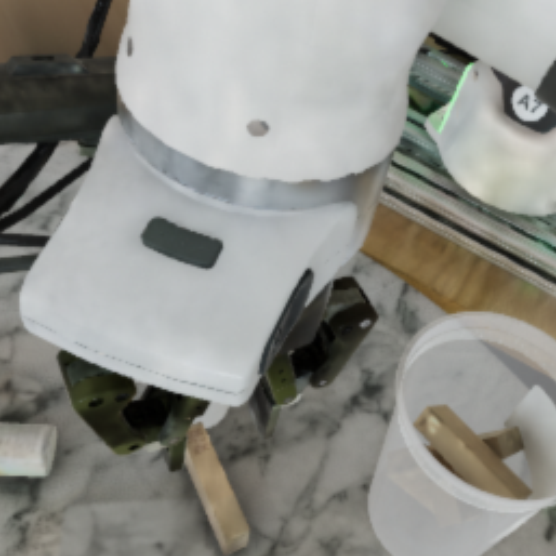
Query: Who is nearer to the camera, the clear plastic container at (440, 526) or the spot at (208, 89)? Answer in JSON.
Result: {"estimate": "spot at (208, 89)"}
Query: Depth to the wooden block at (232, 537), please. (Unit: cm) Answer in JSON.
Result: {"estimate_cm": 40.5}
Query: What's the 3D distance the spot at (308, 258) to the clear plastic container at (440, 526)? (Unit: cm) Answer in JSON.
Result: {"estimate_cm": 22.8}
Query: distance camera the spot at (308, 258)
(Unit: cm) Answer in JSON.
Result: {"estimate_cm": 20.1}
Query: What distance is the spot at (299, 528) from the camera at? (Unit: cm) Answer in JSON.
Result: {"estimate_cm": 43.7}
